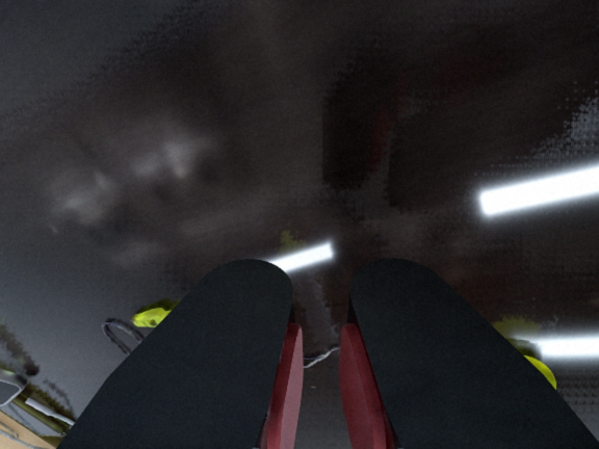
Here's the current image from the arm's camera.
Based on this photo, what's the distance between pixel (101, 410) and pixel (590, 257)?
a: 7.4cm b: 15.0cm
b
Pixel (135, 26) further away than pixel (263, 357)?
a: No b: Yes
b
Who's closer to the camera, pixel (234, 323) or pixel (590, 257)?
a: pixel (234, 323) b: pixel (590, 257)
a
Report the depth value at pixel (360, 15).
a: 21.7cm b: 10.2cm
b
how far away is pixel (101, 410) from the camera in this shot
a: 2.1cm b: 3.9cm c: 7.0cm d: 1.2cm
c
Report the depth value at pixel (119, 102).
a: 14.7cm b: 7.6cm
a
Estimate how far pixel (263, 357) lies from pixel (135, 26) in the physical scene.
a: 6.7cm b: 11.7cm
b
